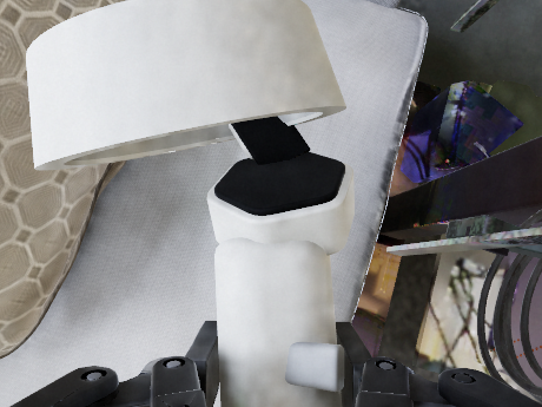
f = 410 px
Say how much deeper the white vr controller @ [297, 203] sits than the spot at [235, 72].
[A] 6.7 centimeters
[B] 1.0 centimeters
[C] 3.5 centimeters
[D] 1.9 centimeters
Answer: C
Which lies at the greater depth: the spot at [0, 94] or the spot at [382, 124]?
[A] the spot at [382, 124]
[B] the spot at [0, 94]
Answer: A
Would you say the spot at [324, 308] is behind the spot at [277, 70], depth-wise, from the camera's view?
[A] Yes
[B] No
Answer: A
distance the spot at [0, 94] and the white vr controller @ [297, 203]
[A] 31.3 centimeters
[B] 18.3 centimeters
Answer: A
What distance is the spot at [533, 248] from the camera at?
[A] 91.9 centimeters
[B] 27.7 centimeters
[C] 50.4 centimeters
[D] 167.4 centimeters
Answer: B
